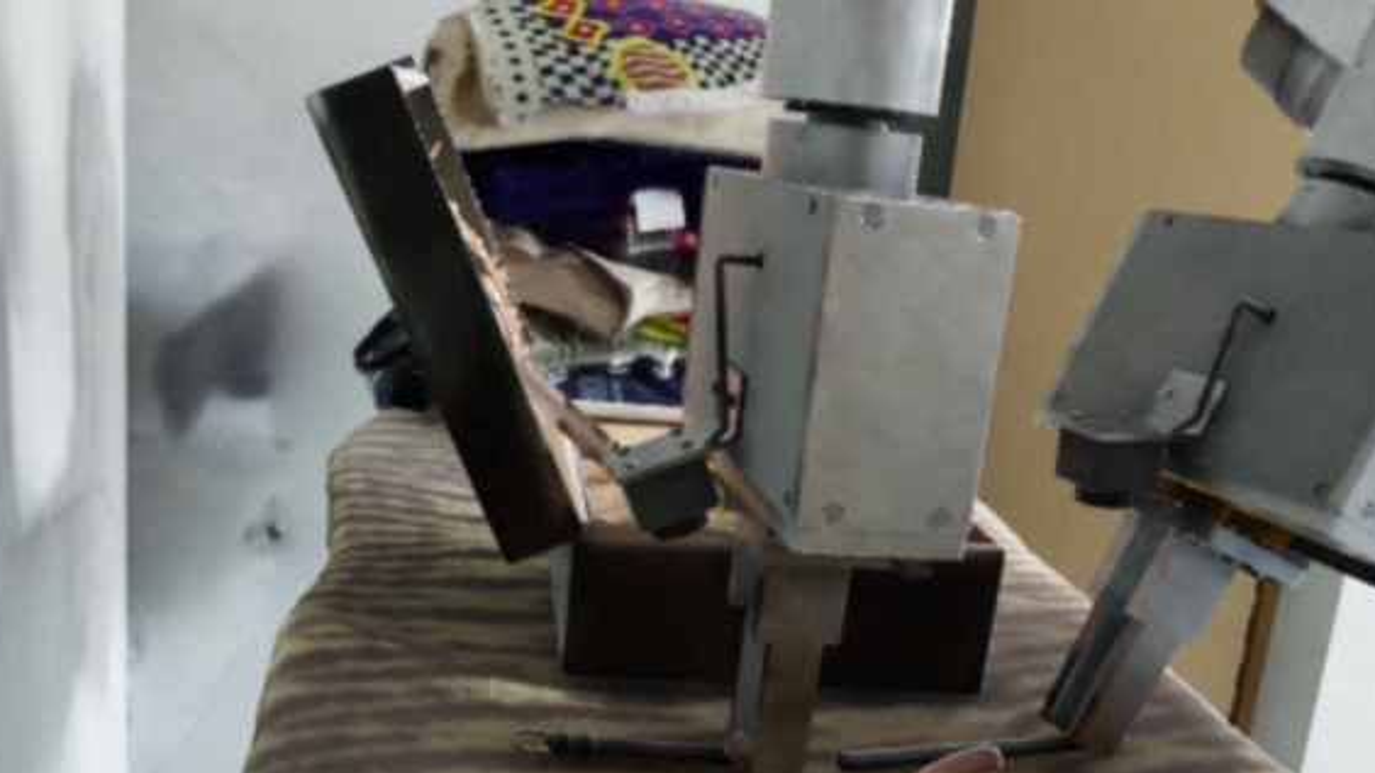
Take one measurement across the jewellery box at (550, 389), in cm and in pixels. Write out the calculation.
Actual span ≈ 23.2 cm
Endpoints: (402, 58), (680, 680)
Apparent span = sqrt((680 - 402)^2 + (680 - 58)^2) = 681 px
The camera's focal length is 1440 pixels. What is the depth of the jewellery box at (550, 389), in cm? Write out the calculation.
Depth = focal length * actual span / apparent span = 1440 * 23.2 / 681 = 49.1 cm
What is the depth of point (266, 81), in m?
1.109
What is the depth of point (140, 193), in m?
1.102
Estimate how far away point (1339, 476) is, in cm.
37.7
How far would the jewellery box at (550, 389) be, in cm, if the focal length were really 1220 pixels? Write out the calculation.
Depth = focal length * actual span / apparent span = 1220 * 23.2 / 681 = 41.6 cm
